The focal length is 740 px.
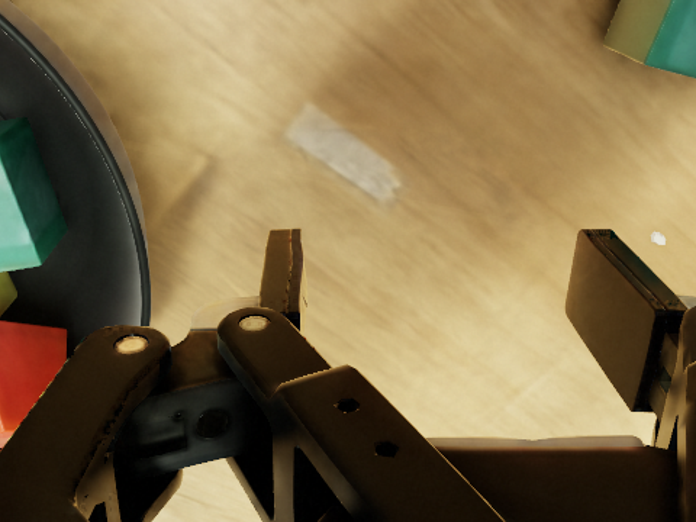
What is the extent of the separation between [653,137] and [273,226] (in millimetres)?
126

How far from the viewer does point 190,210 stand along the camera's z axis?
0.798ft

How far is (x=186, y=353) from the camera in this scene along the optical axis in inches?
4.64

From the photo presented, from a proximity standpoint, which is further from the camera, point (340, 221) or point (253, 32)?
point (340, 221)

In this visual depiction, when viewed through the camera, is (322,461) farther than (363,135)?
No

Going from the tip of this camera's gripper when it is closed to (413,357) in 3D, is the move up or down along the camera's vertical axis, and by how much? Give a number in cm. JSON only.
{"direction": "down", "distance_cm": 3.6}

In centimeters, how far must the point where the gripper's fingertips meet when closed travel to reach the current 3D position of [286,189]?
8.6

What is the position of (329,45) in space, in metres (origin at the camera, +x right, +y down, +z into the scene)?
(-0.005, -0.065, 0.223)

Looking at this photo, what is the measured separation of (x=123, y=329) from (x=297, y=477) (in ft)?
0.12

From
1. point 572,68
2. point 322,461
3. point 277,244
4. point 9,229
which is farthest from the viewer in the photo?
point 572,68

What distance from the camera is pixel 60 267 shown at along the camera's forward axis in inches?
9.49

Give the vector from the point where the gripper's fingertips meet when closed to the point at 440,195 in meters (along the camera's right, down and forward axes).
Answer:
(0.011, -0.022, 0.077)

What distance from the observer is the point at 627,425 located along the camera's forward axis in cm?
29.4

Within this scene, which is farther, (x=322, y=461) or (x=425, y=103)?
(x=425, y=103)

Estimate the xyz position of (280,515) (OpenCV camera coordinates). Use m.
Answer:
(-0.009, 0.036, 0.104)

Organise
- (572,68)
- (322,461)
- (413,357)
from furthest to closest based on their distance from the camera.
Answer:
(413,357), (572,68), (322,461)

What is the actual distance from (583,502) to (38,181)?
18.6 centimetres

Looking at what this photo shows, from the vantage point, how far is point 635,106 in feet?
0.78

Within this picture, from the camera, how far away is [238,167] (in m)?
0.24

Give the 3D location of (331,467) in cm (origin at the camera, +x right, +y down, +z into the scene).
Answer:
(-0.2, 2.3, 8.4)

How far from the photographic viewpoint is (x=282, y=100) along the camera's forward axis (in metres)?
0.23

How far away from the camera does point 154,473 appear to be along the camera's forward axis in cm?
11.3

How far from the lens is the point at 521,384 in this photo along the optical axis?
0.28 m

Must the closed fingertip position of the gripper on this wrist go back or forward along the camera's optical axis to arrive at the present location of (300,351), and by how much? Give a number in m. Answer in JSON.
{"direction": "back", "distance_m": 0.060}

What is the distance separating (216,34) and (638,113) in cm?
13.4

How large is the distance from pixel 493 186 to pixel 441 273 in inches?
1.38
